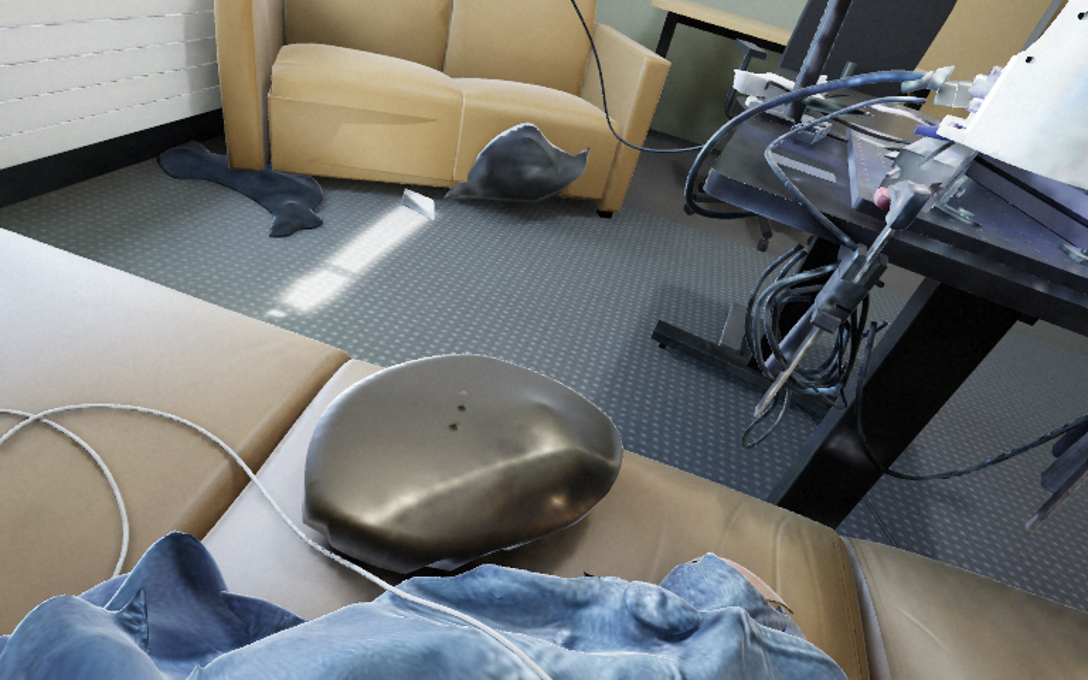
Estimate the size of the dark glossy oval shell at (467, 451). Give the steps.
Actual size ≈ 26.8 cm
Opposite edges: (301, 510), (596, 406)
Size in pixels = √((596 - 301)² + (510 - 406)²) = 313 px
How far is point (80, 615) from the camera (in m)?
0.241
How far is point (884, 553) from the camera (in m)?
0.610
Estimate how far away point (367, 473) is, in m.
0.435
